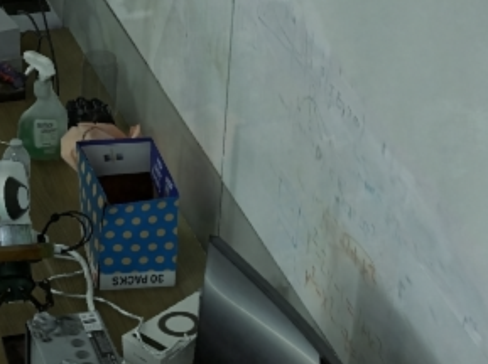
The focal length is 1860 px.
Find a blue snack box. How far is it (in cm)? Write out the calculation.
Location: (119, 251)
Endpoints: (125, 138), (134, 287)
Size in the image = √((134 - 125)² + (287 - 138)²) = 149 px
True size ≈ 33.3 cm
Depth = focal length · true size / size in the image = 1860 · 33.3 / 149 = 415.7 cm
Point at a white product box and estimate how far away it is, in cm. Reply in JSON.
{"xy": [169, 329], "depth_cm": 377.0}
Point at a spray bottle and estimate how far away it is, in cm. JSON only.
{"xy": [46, 118], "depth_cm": 432.1}
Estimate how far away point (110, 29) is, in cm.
457.5
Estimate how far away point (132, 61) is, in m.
4.437
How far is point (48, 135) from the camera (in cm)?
434.3
